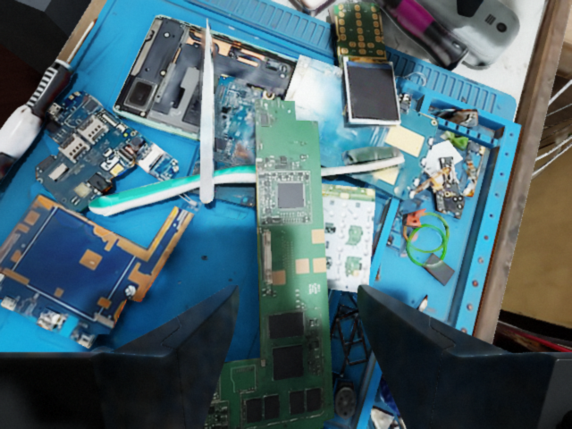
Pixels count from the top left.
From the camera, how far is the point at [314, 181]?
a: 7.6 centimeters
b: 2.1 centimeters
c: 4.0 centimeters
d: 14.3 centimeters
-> d
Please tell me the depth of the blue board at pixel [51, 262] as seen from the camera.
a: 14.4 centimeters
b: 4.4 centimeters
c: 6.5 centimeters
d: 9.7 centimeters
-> a
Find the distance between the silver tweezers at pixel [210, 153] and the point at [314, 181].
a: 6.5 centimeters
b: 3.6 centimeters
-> a
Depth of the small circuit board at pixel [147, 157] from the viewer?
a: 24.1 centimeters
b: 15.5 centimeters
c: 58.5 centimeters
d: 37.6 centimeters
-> b
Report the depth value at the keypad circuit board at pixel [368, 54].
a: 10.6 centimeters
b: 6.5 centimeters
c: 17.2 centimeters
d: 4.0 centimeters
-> c
